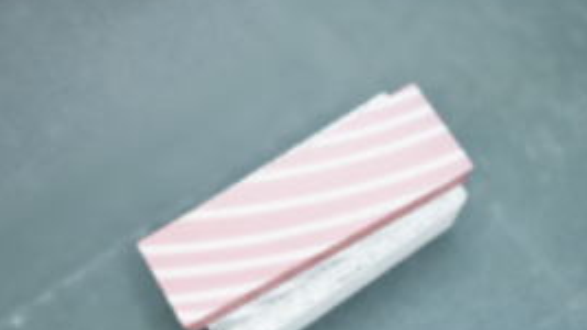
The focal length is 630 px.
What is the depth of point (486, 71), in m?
0.20
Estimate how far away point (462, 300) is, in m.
0.17
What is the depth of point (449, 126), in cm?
18.8
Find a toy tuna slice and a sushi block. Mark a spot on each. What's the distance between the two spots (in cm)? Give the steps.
Toy tuna slice: at (273, 216), depth ≈ 14.2 cm
Sushi block: at (260, 328), depth ≈ 14.5 cm
Gap across the image ≈ 2.6 cm
Depth gap = 14.5 − 14.2 = 0.3 cm
Total distance = √(gap across the image² + depth gap²) = √(2.6² + 0.3²) = 2.6 cm
